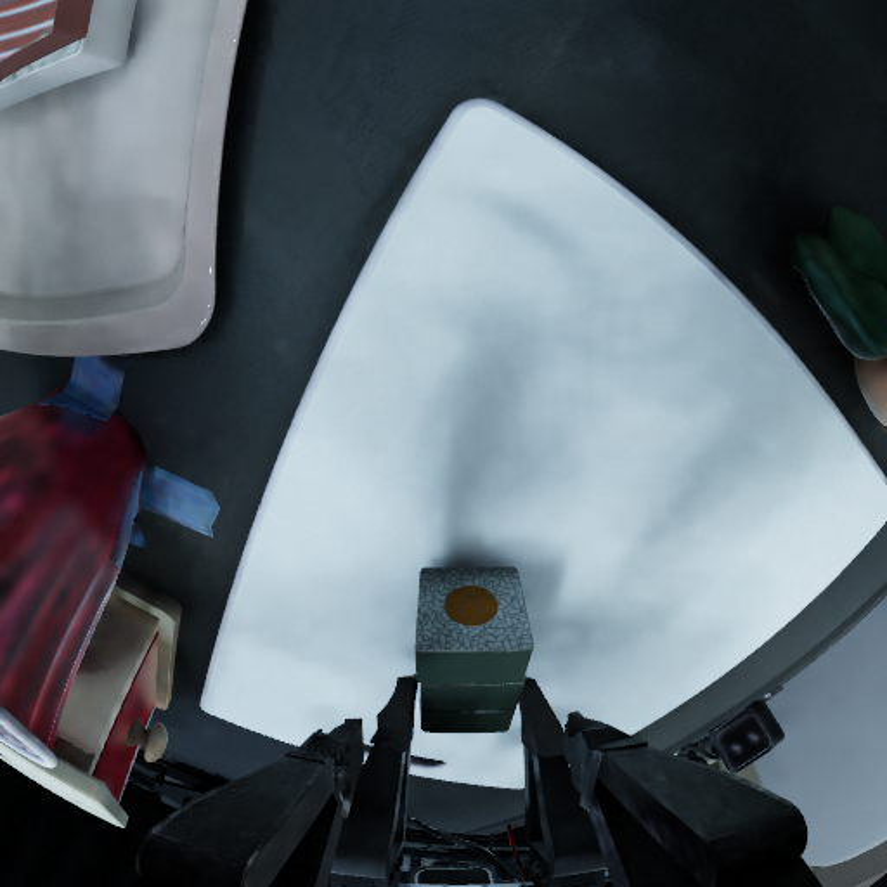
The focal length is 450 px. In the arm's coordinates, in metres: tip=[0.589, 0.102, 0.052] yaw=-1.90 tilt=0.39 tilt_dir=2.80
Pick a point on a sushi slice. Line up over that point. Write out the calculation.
Sushi slice: at (485, 648)
Going straight down, the gripper lands at: (461, 671)
Error right in the image ≈ 0.007 m
Error up in the image ≈ 0.012 m
Image right, in the arm's axes = (cos(yaw), sin(yaw)) = (cos(-1.90), sin(-1.90)) = (-0.323, -0.946)
Image up, in the arm's axes = (-sin(yaw), cos(yaw)) = (0.946, -0.323)
Move = error right × image right + error up × image up = 0.007 × (-0.323, -0.946) + 0.012 × (0.946, -0.323) = (0.009, -0.010) m
Goal = tip + move = (0.589, 0.102) + (0.009, -0.010) = (0.598, 0.092) m
Length of the move = √(0.009² + (-0.010)²) = 0.013 m
Lined up to begin with (within 0.02 m)? 0.013 < 0.02, so yes
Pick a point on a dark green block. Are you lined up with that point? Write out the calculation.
Dark green block: at (432, 700)
Going straight down, the gripper lands at: (461, 671)
Error right in the image ≈ -0.010 m
Error up in the image ≈ -0.023 m
Image right, in the arm's axes = (cos(yaw), sin(yaw)) = (cos(-1.90), sin(-1.90)) = (-0.323, -0.946)
Image up, in the arm's axes = (-sin(yaw), cos(yaw)) = (0.946, -0.323)
Move = error right × image right + error up × image up = -0.010 × (-0.323, -0.946) + (-0.023) × (0.946, -0.323) = (-0.019, 0.017) m
Goal = tip + move = (0.589, 0.102) + (-0.019, 0.017) = (0.570, 0.119) m
Length of the move = √((-0.019)² + 0.017²) = 0.025 m
Lined up (within 0.02 m)? 0.025 ≥ 0.02, so no
